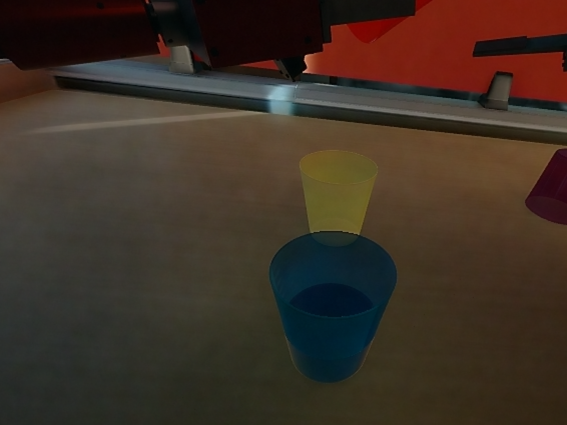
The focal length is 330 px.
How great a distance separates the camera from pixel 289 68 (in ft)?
0.964

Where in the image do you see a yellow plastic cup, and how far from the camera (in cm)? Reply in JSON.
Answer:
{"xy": [323, 172], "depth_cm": 36.2}

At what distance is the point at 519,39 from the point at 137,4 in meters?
0.352

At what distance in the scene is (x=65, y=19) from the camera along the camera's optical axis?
23.9 cm

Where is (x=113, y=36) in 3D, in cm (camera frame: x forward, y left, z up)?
(24.8, 9.5, 11.3)

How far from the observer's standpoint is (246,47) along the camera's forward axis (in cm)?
21.3

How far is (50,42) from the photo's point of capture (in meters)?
0.243

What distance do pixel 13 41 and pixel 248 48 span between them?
130 millimetres

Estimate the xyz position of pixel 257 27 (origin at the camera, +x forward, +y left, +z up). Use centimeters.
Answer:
(20.9, 0.7, 11.2)

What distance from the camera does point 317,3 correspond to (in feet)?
0.688

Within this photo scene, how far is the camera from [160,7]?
0.249 metres

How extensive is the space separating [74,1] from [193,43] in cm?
6.4

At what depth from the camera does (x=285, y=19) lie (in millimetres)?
210

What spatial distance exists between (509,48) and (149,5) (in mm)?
333

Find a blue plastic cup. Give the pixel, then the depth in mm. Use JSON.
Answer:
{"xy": [330, 335], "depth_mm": 179}

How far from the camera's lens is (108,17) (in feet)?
0.795
